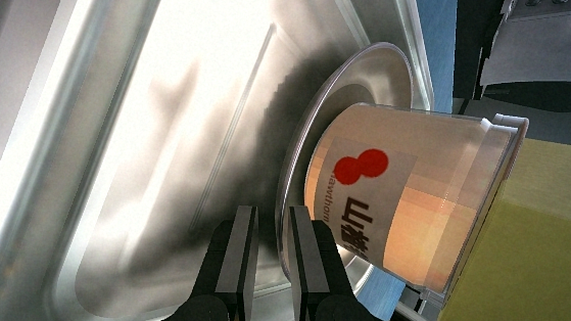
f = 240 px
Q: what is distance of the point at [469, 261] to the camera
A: The depth is 2.8 inches.
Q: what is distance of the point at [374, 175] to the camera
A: The depth is 3.6 inches.
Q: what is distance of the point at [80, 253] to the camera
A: The depth is 2.2 inches.
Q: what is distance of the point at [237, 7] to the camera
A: The depth is 2.8 inches.
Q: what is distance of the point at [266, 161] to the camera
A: The depth is 3.9 inches.
